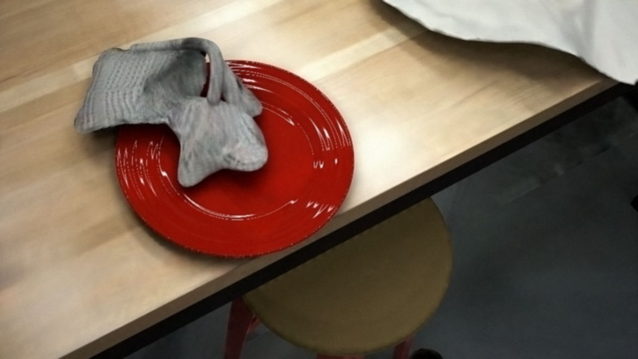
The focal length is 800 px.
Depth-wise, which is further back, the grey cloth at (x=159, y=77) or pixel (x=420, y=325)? pixel (x=420, y=325)
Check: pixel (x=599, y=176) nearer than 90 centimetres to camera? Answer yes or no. no
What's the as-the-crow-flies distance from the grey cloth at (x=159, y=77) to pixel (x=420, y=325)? 54.3 centimetres
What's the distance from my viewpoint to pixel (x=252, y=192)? 87.7 centimetres
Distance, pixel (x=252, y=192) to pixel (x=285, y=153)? 6.5 centimetres
